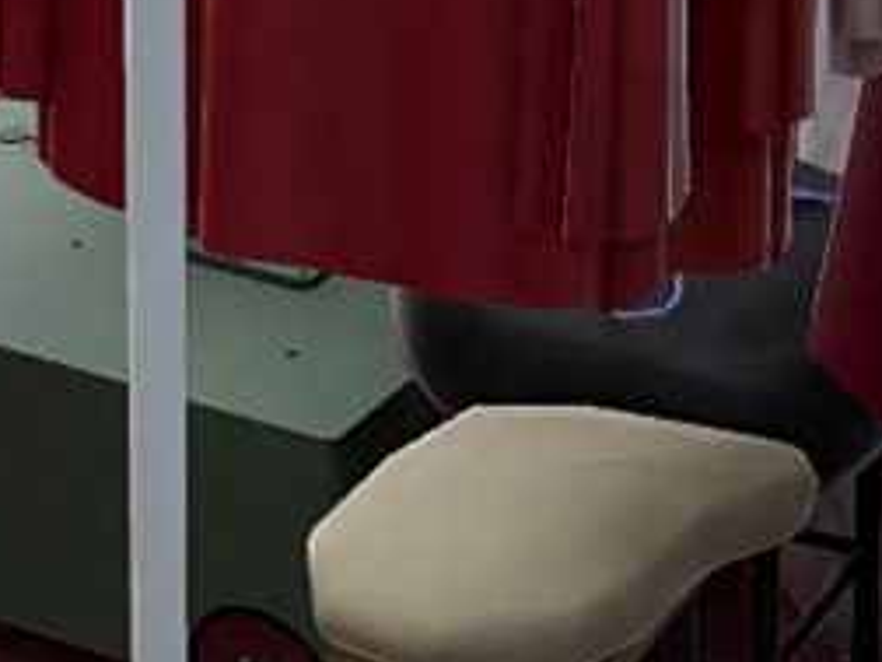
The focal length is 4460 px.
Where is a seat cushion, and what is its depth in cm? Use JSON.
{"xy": [537, 509], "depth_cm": 295.5}
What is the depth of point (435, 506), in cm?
297.7
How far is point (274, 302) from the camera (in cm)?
349.3
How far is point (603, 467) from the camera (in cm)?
298.9
